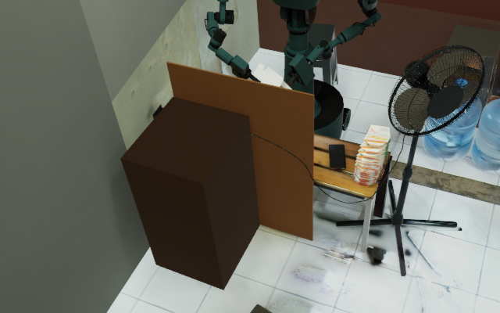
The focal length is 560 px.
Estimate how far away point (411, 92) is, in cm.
218.3
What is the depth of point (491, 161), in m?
3.107
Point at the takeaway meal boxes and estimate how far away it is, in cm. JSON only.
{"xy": [381, 139], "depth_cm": 250.9}
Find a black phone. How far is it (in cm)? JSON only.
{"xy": [341, 160], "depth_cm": 268.4}
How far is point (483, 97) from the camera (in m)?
3.288
